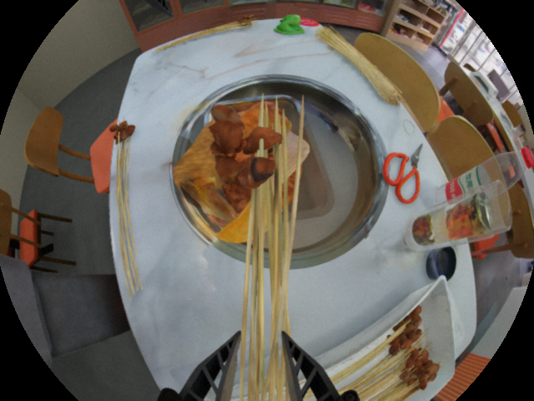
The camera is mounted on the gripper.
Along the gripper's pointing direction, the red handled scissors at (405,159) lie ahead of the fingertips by 21.3 centimeters.
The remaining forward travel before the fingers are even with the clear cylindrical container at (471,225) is 3.1 centimeters.
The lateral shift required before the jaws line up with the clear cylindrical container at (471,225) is 23.6 centimeters to the right.
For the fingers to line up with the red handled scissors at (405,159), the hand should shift 26.9 centimeters to the right.
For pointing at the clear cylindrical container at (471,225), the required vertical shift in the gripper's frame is up.
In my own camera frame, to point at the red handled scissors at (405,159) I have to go up.
